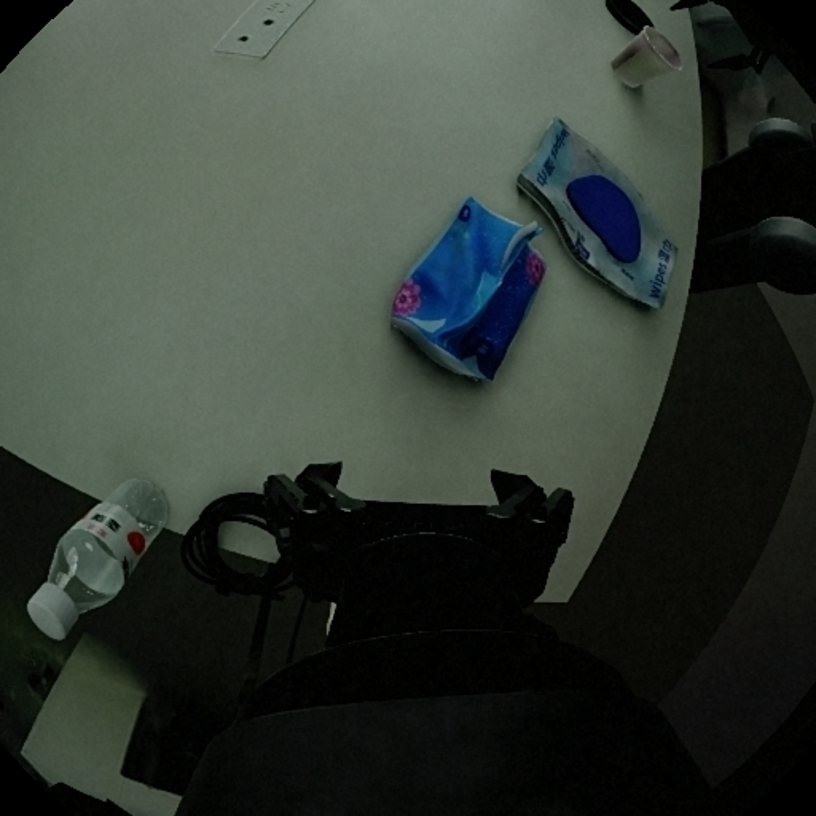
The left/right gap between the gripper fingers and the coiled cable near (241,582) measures 16.5 cm to the left.
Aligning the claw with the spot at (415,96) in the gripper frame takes 0.1 cm to the right and 32.8 cm up.
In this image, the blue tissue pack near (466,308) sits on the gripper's right.
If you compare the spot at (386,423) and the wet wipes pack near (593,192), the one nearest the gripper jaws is the spot at (386,423).
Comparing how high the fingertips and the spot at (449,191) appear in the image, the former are lower.
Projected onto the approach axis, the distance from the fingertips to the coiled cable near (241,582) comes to 4.6 cm.
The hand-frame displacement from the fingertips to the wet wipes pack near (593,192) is 18.7 cm to the right, 25.2 cm up and 9.8 cm forward.
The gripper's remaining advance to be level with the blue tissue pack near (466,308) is 3.8 cm.
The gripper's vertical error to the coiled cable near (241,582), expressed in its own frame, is 13.6 cm down.
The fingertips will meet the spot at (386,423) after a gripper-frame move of 2.4 cm to the left, 1.4 cm up and 8.4 cm forward.
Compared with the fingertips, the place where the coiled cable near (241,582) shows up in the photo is lower.
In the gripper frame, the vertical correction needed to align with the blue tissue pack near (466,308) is 10.7 cm up.
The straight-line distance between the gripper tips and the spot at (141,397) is 24.6 cm.
